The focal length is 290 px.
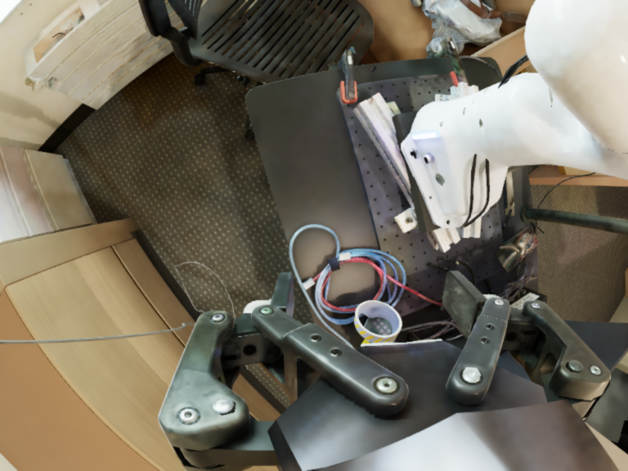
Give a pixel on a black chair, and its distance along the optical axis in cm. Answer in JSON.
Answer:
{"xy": [287, 47], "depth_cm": 72.5}

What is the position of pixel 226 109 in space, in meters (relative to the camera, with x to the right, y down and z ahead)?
(-0.377, -0.542, 1.139)

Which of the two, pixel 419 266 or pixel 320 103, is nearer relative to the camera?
pixel 320 103

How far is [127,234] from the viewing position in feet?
3.306

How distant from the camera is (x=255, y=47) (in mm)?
712

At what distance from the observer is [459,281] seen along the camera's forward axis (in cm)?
13.7

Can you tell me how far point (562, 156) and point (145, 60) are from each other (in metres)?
1.232

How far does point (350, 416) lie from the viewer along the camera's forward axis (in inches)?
2.49

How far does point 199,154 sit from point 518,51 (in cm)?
124.1

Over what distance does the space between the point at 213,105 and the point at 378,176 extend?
0.941 m

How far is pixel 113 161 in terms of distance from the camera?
1083 millimetres

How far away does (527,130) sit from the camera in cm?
23.5

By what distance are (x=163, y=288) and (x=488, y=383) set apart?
119.2 centimetres

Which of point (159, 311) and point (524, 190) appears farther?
point (159, 311)

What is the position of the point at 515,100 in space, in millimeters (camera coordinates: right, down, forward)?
(213, -142, 235)

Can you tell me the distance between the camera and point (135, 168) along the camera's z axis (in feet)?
3.633

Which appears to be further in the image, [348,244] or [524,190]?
[524,190]

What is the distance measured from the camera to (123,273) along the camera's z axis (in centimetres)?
83.2
